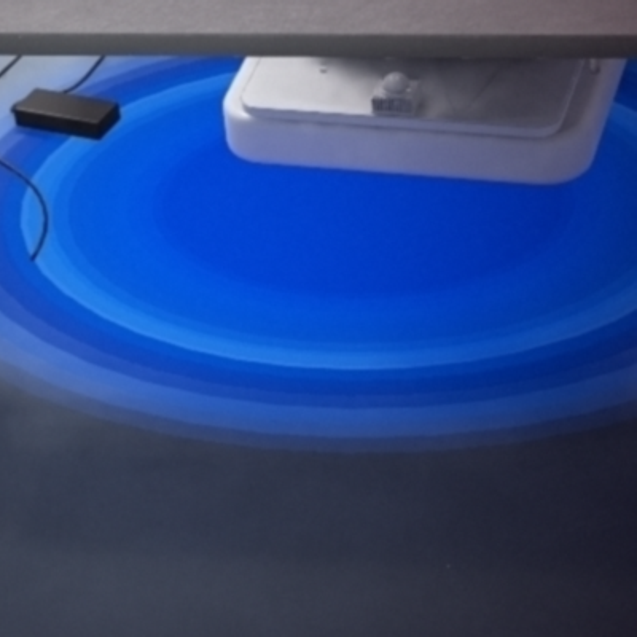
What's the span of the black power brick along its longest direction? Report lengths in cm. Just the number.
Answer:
17
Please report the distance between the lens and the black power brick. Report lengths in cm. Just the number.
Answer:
437
